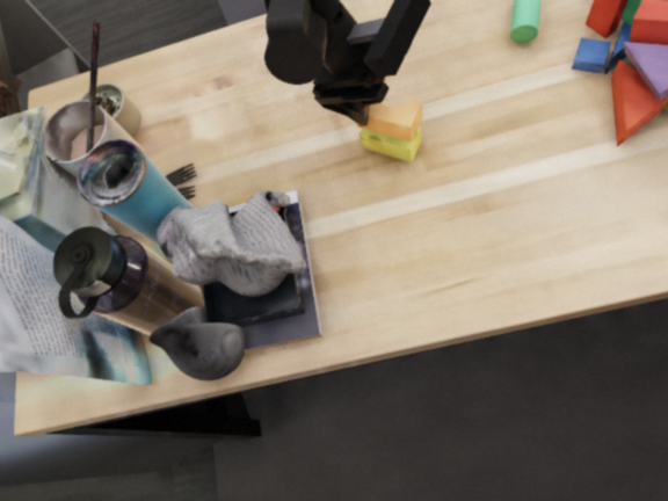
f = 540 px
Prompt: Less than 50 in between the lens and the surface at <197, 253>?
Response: Yes.

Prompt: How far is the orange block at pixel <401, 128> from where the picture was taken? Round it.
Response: It's 27 in away.

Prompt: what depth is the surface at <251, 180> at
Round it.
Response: Roughly 31 in from the viewpoint.

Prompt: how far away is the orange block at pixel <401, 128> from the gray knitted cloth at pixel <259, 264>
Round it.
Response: Looks like 10 in.

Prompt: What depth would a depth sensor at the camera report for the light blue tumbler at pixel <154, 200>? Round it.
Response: 25 in or so.

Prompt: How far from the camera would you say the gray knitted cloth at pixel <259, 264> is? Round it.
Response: It's roughly 24 in from the lens.

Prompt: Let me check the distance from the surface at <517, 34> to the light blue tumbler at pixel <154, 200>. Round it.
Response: 21 in or so.

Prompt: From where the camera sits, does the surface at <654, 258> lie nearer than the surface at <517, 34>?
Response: Yes.

